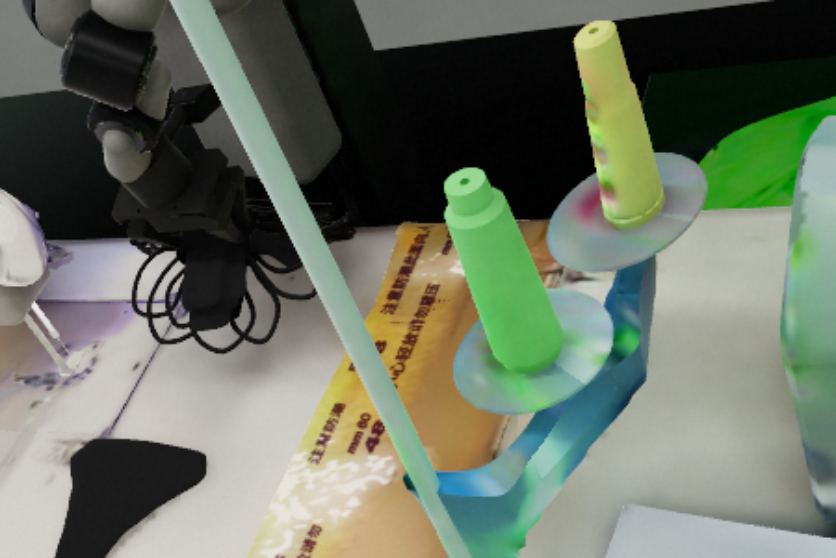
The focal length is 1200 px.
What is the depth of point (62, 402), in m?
1.23
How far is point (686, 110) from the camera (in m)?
1.67
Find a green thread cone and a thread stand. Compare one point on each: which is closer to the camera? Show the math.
Green thread cone: pixel (509, 272), depth ≈ 69.9 cm
Thread stand: pixel (617, 361), depth ≈ 78.0 cm
Comparison: 69.9 < 78.0
Answer: green thread cone
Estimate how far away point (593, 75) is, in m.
0.75
